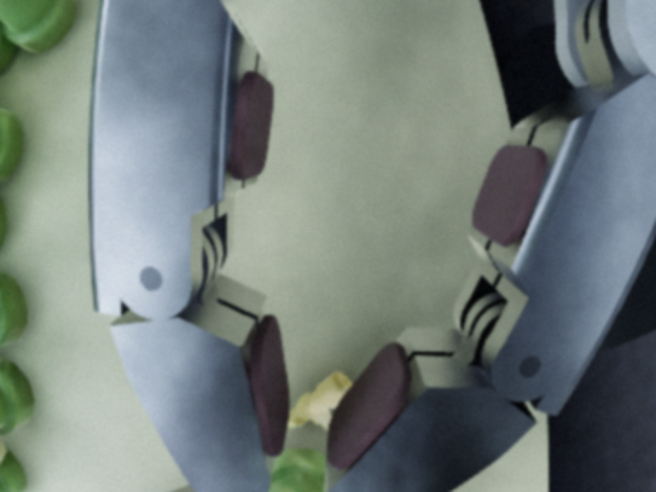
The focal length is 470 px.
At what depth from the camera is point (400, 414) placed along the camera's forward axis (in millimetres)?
93

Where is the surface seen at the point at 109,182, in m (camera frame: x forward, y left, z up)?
(0.083, 0.043, 0.012)

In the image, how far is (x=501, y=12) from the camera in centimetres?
85.2

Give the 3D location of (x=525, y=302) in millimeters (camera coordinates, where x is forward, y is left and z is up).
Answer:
(86, -39, -12)

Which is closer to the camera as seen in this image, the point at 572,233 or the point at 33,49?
the point at 572,233

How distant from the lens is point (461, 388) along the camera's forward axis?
0.300 ft

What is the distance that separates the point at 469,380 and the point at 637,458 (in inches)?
48.08

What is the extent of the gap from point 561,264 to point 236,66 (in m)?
0.073

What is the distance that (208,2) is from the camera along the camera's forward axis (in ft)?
0.247

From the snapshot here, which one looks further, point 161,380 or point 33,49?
point 33,49

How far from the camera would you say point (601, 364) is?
0.897 meters

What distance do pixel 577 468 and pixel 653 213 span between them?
3.691 feet

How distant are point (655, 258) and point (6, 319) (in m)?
0.807

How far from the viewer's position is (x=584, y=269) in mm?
84

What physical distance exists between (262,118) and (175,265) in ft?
0.121

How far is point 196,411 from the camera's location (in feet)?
0.312

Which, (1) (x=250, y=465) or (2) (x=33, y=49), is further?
(2) (x=33, y=49)

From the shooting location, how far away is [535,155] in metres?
0.085

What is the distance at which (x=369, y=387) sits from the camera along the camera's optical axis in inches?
4.43

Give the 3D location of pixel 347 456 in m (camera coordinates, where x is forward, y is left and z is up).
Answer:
(0.098, -0.004, -0.048)
